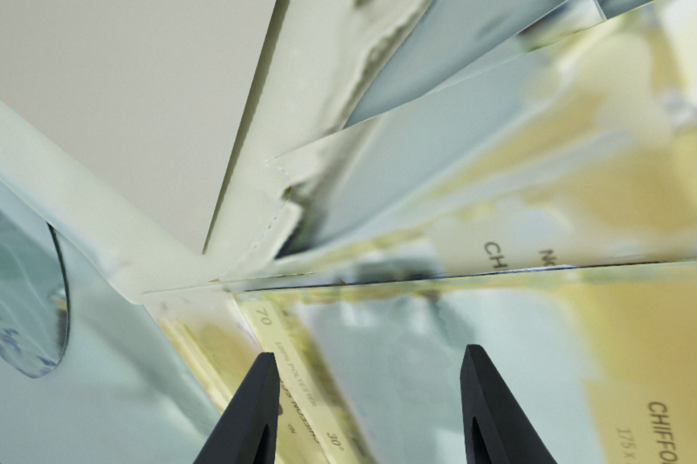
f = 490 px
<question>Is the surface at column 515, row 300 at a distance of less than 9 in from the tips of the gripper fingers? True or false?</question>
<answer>true</answer>
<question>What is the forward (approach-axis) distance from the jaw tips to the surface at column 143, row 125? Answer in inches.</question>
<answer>approximately 7.7 in</answer>
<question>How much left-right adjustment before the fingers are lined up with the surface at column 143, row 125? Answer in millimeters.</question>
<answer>136 mm left</answer>
